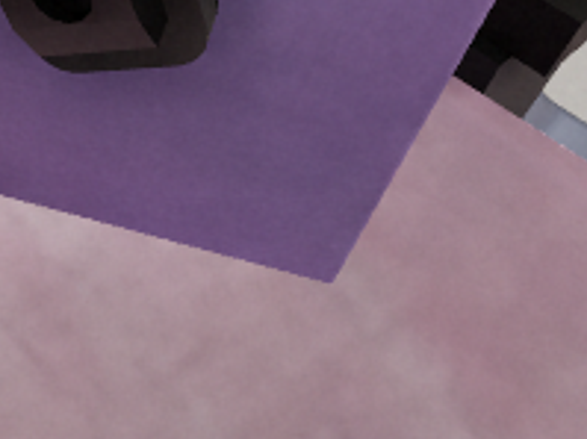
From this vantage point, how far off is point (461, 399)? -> 20.7 centimeters.
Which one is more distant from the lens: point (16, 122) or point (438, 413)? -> Point (438, 413).
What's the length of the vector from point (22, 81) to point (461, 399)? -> 15.1 centimeters.
